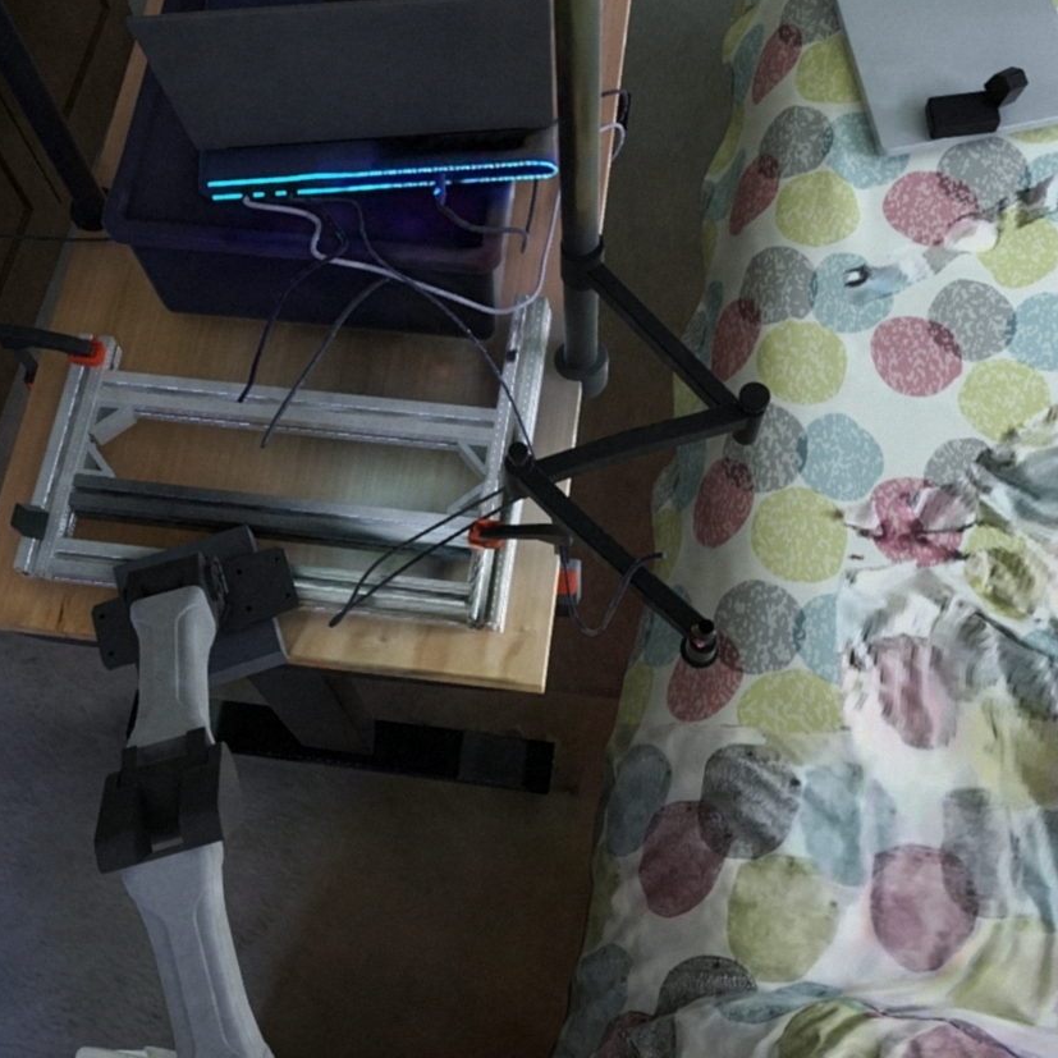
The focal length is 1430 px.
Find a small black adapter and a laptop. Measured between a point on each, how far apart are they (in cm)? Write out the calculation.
Small black adapter: pixel (998, 92), depth ≈ 192.4 cm
Laptop: pixel (472, 83), depth ≈ 131.9 cm
Gap across the image ≈ 70.1 cm
Depth gap = 192.4 − 131.9 = 60.5 cm
Straight-line distance = √(gap across the image² + depth gap²) = √(70.1² + 60.5²) = 92.6 cm
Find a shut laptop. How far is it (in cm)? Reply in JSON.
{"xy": [901, 56], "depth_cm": 201.7}
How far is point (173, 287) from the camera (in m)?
1.52
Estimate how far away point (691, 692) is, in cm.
175.9
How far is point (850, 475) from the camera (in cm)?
179.3
